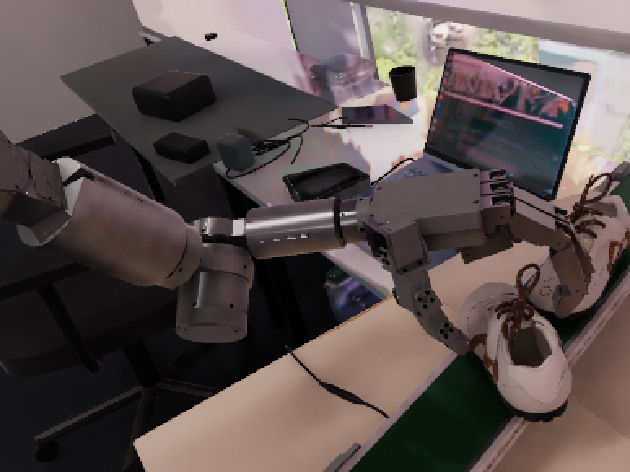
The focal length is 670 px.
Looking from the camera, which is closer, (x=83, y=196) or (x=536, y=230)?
(x=83, y=196)

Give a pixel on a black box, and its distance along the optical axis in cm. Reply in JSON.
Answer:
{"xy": [170, 95], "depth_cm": 189.5}

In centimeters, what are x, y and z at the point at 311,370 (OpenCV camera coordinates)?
(-0.3, 16.0, 80.2)

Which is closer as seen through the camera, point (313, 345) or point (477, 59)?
point (313, 345)

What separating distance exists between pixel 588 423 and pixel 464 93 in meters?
0.786

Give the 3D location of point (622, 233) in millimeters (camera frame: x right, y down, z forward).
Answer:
(331, -3, 692)

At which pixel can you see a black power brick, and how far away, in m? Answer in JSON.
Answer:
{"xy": [178, 144], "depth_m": 1.703}

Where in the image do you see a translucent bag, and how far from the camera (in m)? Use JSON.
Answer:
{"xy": [345, 65], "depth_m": 1.884}

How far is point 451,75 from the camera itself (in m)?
1.302

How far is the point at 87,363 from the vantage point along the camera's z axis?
4.415ft

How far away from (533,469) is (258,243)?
0.337 meters

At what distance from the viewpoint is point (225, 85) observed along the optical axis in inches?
83.84

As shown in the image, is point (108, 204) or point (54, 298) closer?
point (108, 204)

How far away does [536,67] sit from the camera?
1.118 meters

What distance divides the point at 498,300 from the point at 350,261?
0.534 meters

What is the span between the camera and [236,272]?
0.638 m

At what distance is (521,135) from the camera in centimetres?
115.9

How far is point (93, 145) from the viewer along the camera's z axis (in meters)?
1.717

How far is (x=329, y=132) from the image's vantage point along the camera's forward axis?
1.652m

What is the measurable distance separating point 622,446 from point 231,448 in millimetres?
400

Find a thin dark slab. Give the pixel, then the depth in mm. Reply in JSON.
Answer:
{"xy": [385, 114], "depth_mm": 1639}
